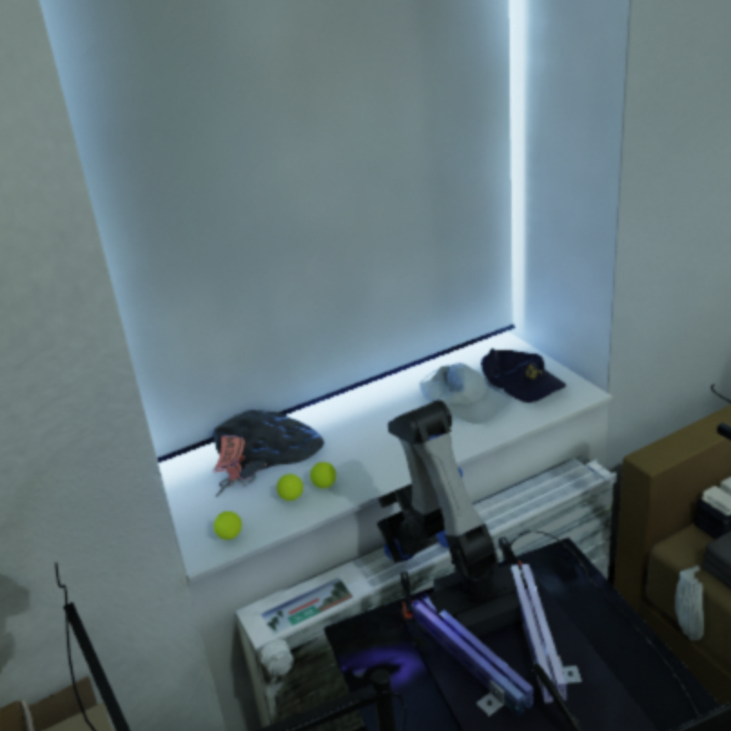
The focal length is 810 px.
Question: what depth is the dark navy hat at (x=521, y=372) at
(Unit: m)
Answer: approximately 2.33 meters

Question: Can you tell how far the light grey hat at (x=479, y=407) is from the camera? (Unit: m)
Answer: approximately 2.26 meters

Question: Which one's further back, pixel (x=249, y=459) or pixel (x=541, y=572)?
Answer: pixel (x=249, y=459)

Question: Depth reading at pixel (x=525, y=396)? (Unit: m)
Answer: approximately 2.30 meters

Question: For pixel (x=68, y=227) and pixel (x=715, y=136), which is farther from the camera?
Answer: pixel (x=715, y=136)

